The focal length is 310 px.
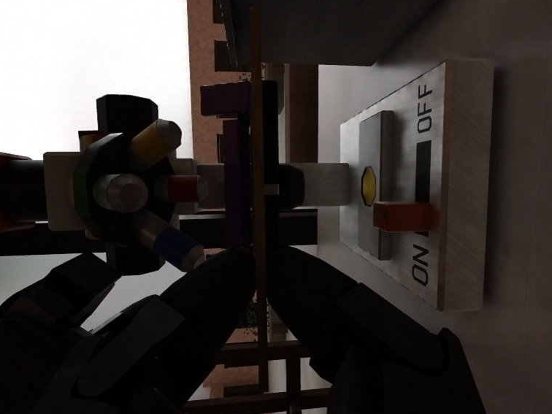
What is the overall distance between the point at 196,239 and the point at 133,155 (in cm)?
38.2

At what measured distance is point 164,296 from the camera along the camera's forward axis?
0.295ft

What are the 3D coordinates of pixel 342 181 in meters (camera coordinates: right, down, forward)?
(0.053, -0.020, 0.242)

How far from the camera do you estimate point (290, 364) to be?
264 mm

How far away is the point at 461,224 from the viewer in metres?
0.123

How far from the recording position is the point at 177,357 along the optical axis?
9.8 cm

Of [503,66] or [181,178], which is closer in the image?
[503,66]

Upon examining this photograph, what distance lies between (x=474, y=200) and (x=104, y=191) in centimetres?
14.6

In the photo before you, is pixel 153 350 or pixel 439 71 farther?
pixel 439 71

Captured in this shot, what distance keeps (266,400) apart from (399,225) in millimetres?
213

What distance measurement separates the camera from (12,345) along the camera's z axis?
0.137m

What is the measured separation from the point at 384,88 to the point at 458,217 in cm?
14.3

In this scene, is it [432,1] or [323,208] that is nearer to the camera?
[432,1]

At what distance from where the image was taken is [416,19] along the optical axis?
17.8 centimetres

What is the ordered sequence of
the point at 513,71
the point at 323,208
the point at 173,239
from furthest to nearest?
the point at 323,208 > the point at 173,239 > the point at 513,71

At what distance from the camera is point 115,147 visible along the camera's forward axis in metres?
0.146

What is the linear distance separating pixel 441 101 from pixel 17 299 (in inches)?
8.03

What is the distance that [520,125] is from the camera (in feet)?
0.371

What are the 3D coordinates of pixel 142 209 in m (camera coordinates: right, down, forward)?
(-0.067, 0.001, 0.160)

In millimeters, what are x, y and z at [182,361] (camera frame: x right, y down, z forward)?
(-29, 48, 97)

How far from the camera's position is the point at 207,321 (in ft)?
0.285

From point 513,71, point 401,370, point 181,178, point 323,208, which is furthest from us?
point 323,208

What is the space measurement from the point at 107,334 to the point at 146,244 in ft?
0.353
